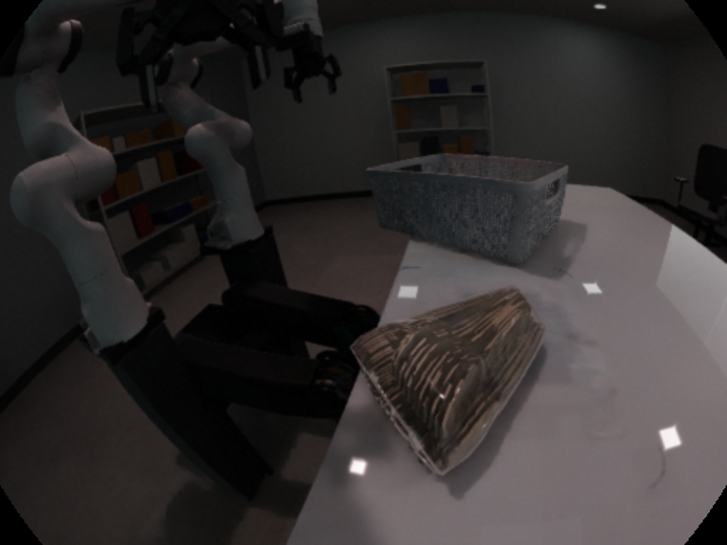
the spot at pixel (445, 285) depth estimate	386 mm
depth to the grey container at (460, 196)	427 mm
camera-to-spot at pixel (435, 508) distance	142 mm
